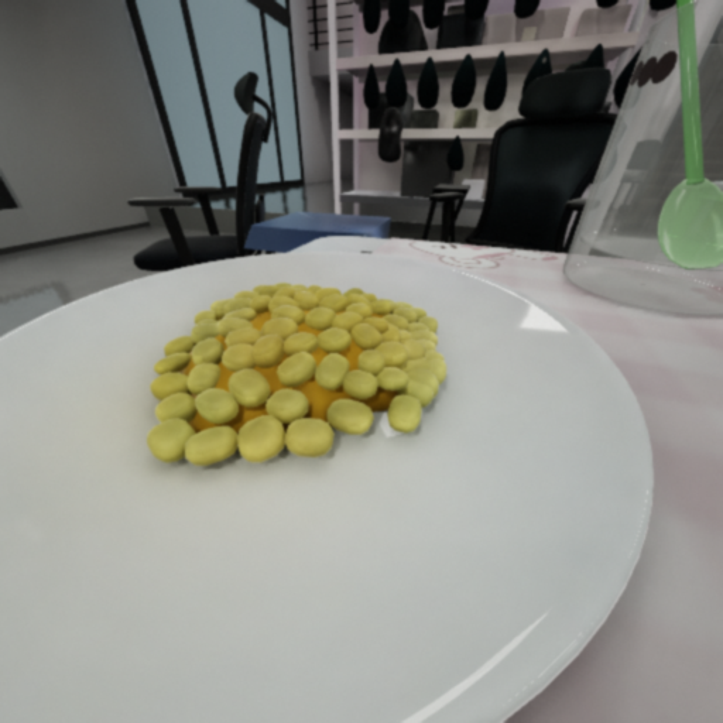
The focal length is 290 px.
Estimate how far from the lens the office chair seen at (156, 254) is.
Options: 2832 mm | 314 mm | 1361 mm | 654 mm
1361 mm
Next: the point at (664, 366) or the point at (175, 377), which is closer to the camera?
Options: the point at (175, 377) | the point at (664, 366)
the point at (175, 377)
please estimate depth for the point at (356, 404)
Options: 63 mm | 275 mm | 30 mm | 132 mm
63 mm
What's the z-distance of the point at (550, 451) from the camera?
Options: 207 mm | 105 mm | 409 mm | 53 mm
53 mm
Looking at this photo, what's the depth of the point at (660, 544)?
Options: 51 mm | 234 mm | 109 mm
51 mm
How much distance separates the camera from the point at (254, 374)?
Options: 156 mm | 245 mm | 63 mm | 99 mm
63 mm
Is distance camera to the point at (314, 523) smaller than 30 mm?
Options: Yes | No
No
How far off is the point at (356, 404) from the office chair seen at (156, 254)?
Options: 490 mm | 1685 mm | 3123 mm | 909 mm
1685 mm
